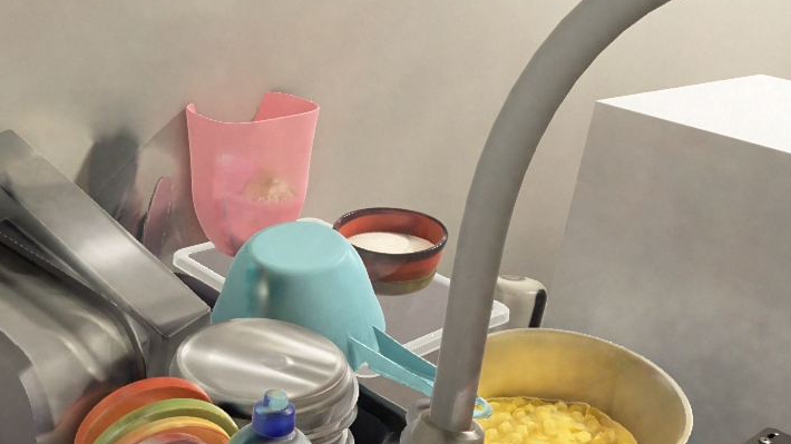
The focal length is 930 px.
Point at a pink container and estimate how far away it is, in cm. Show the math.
Pixel: (230, 189)
Edges: (191, 178), (308, 170)
Apparent size = sqrt((308 - 191)^2 + (178 - 170)^2) = 117 px
True size: about 12.7 cm
Distance from the camera = focal length * true size / apparent size = 930 * 12.7 / 117 = 100.9 cm
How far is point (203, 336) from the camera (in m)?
0.713
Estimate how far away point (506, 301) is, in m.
1.149
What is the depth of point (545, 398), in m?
0.919
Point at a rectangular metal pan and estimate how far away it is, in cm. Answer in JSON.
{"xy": [163, 305], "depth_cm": 73.1}
